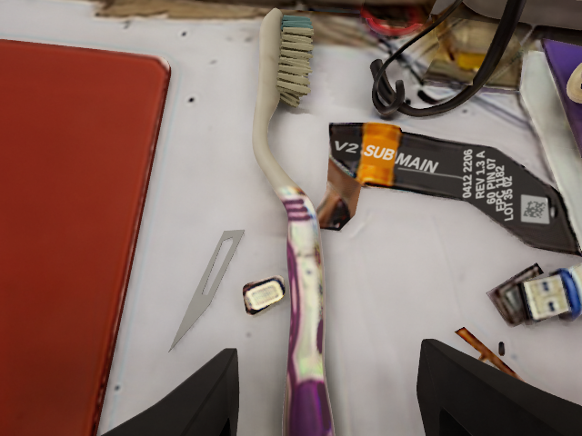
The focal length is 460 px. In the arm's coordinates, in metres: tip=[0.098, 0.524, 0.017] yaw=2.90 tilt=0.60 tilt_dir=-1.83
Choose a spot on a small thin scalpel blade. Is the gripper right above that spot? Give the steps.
Small thin scalpel blade: at (204, 300)
Going straight down, the gripper lands at: (319, 364)
Gap right in the image ≈ -0.033 m
Gap up in the image ≈ 0.019 m
Image right, in the arm's axes = (cos(yaw), sin(yaw)) = (cos(2.90), sin(2.90)) = (-0.971, 0.239)
Image up, in the arm's axes = (-sin(yaw), cos(yaw)) = (-0.239, -0.971)
Move = gap right × image right + gap up × image up = -0.033 × (-0.971, 0.239) + 0.019 × (-0.239, -0.971) = (0.028, -0.026) m
Target = tip + move = (0.098, 0.524) + (0.028, -0.026) = (0.126, 0.498) m
Length of the move = √(0.028² + (-0.026)²) = 0.038 m
Lined up (within 0.02 m)? 0.038 ≥ 0.02, so no
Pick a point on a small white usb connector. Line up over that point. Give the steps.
Small white usb connector: at (549, 303)
Going straight down, the gripper lands at: (319, 364)
Gap right in the image ≈ 0.068 m
Gap up in the image ≈ 0.017 m
Image right, in the arm's axes = (cos(yaw), sin(yaw)) = (cos(2.90), sin(2.90)) = (-0.971, 0.239)
Image up, in the arm's axes = (-sin(yaw), cos(yaw)) = (-0.239, -0.971)
Move = gap right × image right + gap up × image up = 0.068 × (-0.971, 0.239) + 0.017 × (-0.239, -0.971) = (-0.070, 0.000) m
Target = tip + move = (0.098, 0.524) + (-0.070, 0.000) = (0.028, 0.524) m
Length of the move = √((-0.070)² + 0.000²) = 0.070 m
Lined up already (within 0.02 m)? 0.070 ≥ 0.02, so no
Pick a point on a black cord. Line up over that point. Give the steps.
Black cord: at (396, 102)
Going straight down, the gripper lands at: (319, 364)
Gap right in the image ≈ 0.027 m
Gap up in the image ≈ 0.082 m
Image right, in the arm's axes = (cos(yaw), sin(yaw)) = (cos(2.90), sin(2.90)) = (-0.971, 0.239)
Image up, in the arm's axes = (-sin(yaw), cos(yaw)) = (-0.239, -0.971)
Move = gap right × image right + gap up × image up = 0.027 × (-0.971, 0.239) + 0.082 × (-0.239, -0.971) = (-0.046, -0.073) m
Target = tip + move = (0.098, 0.524) + (-0.046, -0.073) = (0.052, 0.451) m
Length of the move = √((-0.046)² + (-0.073)²) = 0.086 m
Lined up already (within 0.02 m)? 0.086 ≥ 0.02, so no
